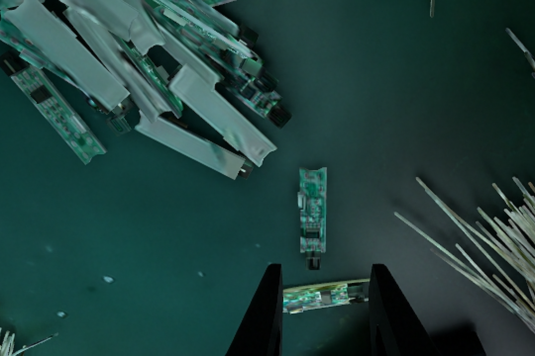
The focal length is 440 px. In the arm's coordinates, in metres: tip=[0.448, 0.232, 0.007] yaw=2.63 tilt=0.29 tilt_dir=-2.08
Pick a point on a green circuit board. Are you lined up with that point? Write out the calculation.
Green circuit board: pixel (312, 208)
Where the gripper would land: (323, 221)
Gap right in the picture ≈ -0.003 m
Gap up in the picture ≈ 0.005 m
Picture right, in the arm's axes = (cos(yaw), sin(yaw)) = (cos(2.63), sin(2.63)) = (-0.872, 0.490)
Picture up, in the arm's axes = (-sin(yaw), cos(yaw)) = (-0.490, -0.872)
Move = gap right × picture right + gap up × picture up = -0.003 × (-0.872, 0.490) + 0.005 × (-0.490, -0.872) = (0.000, -0.006) m
Goal = tip + move = (0.448, 0.232) + (0.000, -0.006) = (0.448, 0.226) m
Length of the move = √(0.000² + (-0.006)²) = 0.006 m
Lined up (within 0.02 m)? 0.006 < 0.02, so yes
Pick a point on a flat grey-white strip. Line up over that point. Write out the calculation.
Flat grey-white strip: pixel (87, 65)
Where the gripper would land: (323, 221)
Gap right in the picture ≈ -0.062 m
Gap up in the picture ≈ 0.052 m
Picture right, in the arm's axes = (cos(yaw), sin(yaw)) = (cos(2.63), sin(2.63)) = (-0.872, 0.490)
Picture up, in the arm's axes = (-sin(yaw), cos(yaw)) = (-0.490, -0.872)
Move = gap right × picture right + gap up × picture up = -0.062 × (-0.872, 0.490) + 0.052 × (-0.490, -0.872) = (0.029, -0.076) m
Goal = tip + move = (0.448, 0.232) + (0.029, -0.076) = (0.477, 0.156) m
Length of the move = √(0.029² + (-0.076)²) = 0.081 m
Lined up to begin with (within 0.02 m)? 0.081 ≥ 0.02, so no
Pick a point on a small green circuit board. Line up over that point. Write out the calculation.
Small green circuit board: pixel (46, 97)
Where the gripper would land: (323, 221)
Gap right in the picture ≈ -0.079 m
Gap up in the picture ≈ 0.041 m
Picture right, in the arm's axes = (cos(yaw), sin(yaw)) = (cos(2.63), sin(2.63)) = (-0.872, 0.490)
Picture up, in the arm's axes = (-sin(yaw), cos(yaw)) = (-0.490, -0.872)
Move = gap right × picture right + gap up × picture up = -0.079 × (-0.872, 0.490) + 0.041 × (-0.490, -0.872) = (0.049, -0.074) m
Goal = tip + move = (0.448, 0.232) + (0.049, -0.074) = (0.497, 0.158) m
Length of the move = √(0.049² + (-0.074)²) = 0.089 m
Lined up to begin with (within 0.02 m)? 0.089 ≥ 0.02, so no
